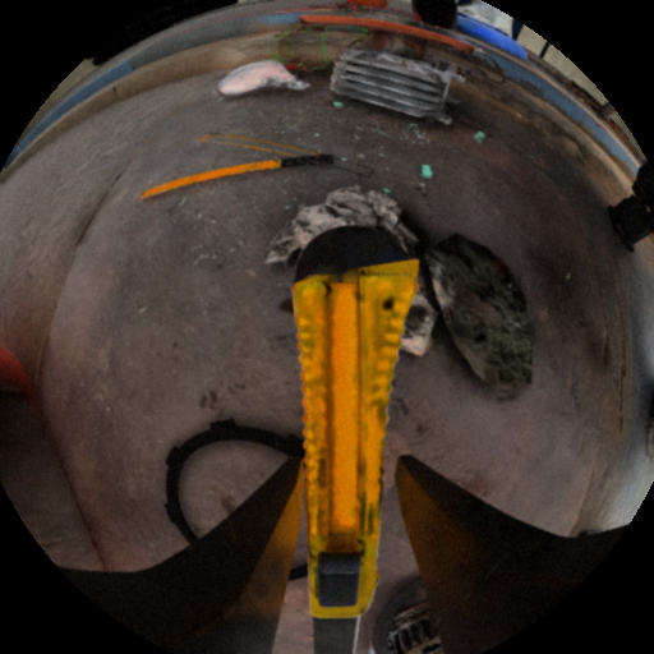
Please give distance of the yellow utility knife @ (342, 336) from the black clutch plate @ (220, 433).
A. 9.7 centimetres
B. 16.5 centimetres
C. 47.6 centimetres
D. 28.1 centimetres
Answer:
A. 9.7 centimetres
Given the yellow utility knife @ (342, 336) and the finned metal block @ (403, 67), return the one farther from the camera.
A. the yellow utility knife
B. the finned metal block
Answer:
B. the finned metal block
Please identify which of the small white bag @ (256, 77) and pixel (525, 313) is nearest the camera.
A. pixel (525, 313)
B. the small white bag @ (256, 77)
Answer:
A. pixel (525, 313)
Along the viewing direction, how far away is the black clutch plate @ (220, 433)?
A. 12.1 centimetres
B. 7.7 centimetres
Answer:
A. 12.1 centimetres
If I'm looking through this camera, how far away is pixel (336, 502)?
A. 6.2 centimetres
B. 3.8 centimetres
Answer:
A. 6.2 centimetres
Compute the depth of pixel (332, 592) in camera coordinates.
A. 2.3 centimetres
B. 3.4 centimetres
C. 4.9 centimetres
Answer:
C. 4.9 centimetres
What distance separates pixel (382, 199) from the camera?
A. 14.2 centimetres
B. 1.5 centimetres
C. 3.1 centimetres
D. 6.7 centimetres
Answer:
A. 14.2 centimetres
